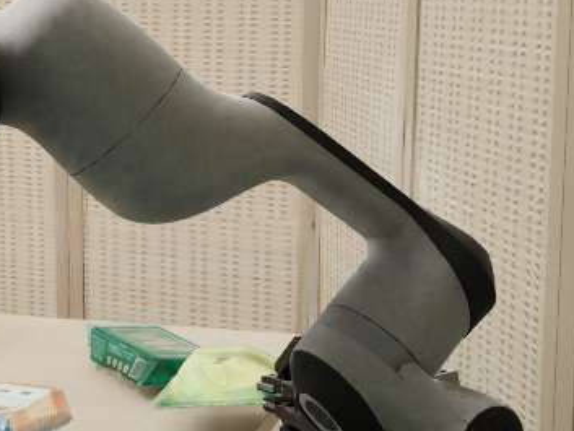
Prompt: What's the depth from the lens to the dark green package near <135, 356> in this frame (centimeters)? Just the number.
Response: 150

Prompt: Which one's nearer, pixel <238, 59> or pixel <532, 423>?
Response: pixel <532, 423>

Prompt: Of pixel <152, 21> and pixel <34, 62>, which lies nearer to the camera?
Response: pixel <34, 62>

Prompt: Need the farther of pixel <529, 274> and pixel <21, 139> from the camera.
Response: pixel <21, 139>

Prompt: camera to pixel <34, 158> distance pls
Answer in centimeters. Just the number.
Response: 261

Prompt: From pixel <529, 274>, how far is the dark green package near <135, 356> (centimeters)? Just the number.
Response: 43

